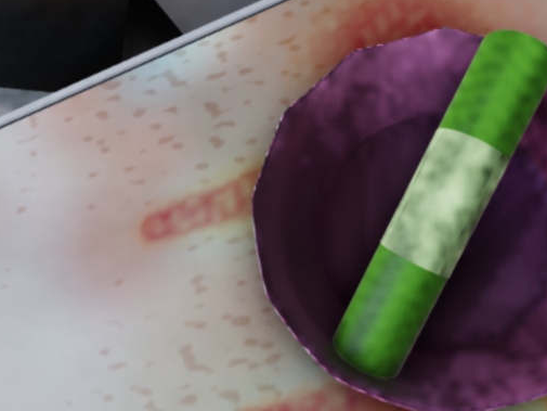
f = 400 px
**What's the camera's distance to the surface at 489,153?**
approx. 0.062 meters

**distance from camera to the surface at 479,104?**
approx. 0.063 meters

**How far does the surface at 408,80 sit from the green small tube seen at 455,193?**
approx. 0.035 meters

**For this image, determine the depth of the surface at 522,128.**
approx. 0.063 meters

**Compare the green small tube seen at 455,193 with the surface at 408,80: which one is closer to the camera?**
the green small tube seen at 455,193

